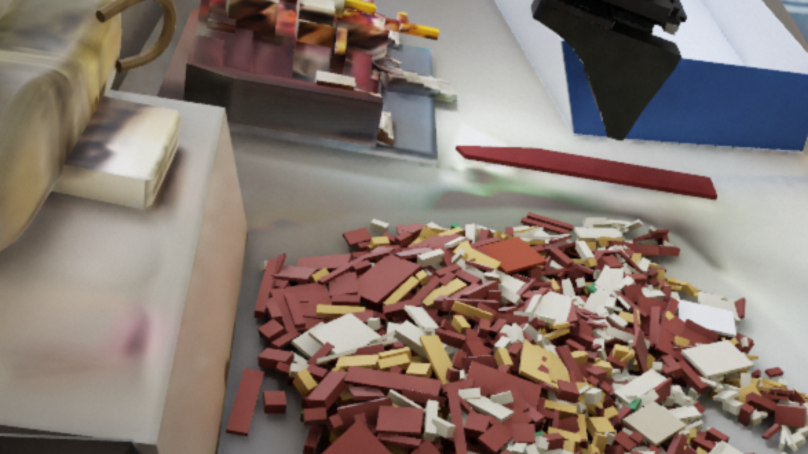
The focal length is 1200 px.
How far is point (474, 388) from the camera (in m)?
0.581
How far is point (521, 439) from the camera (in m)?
0.560
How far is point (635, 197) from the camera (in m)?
0.858
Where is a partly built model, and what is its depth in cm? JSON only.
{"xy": [340, 90], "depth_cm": 82.8}
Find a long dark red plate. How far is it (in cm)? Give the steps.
Position in the image: (569, 160)
Edge pixels: (455, 145), (714, 188)
Size in the image = √((714 − 455)² + (188 − 145)²) = 263 px
Physical size ≈ 19.3 cm
Depth = focal length × physical size / size in the image = 1200 × 19.3 / 263 = 88.1 cm
